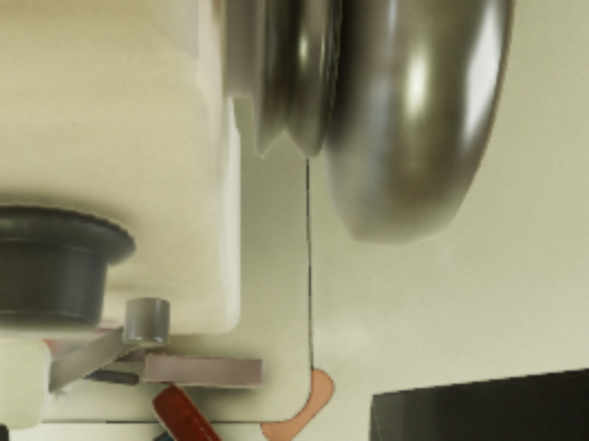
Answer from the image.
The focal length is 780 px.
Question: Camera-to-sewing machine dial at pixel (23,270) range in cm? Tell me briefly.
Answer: Somewhere near 18.6 centimetres.

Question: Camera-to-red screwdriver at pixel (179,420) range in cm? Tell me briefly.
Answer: Somewhere near 31.6 centimetres.

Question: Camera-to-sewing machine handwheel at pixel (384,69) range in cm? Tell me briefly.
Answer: Somewhere near 14.4 centimetres.

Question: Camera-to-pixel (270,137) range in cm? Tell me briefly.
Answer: Somewhere near 17.9 centimetres.

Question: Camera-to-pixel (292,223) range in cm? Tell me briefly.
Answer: Somewhere near 36.3 centimetres.

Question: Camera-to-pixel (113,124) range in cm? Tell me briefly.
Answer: Somewhere near 14.7 centimetres.

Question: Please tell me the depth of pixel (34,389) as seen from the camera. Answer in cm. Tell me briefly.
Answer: About 26.0 centimetres.

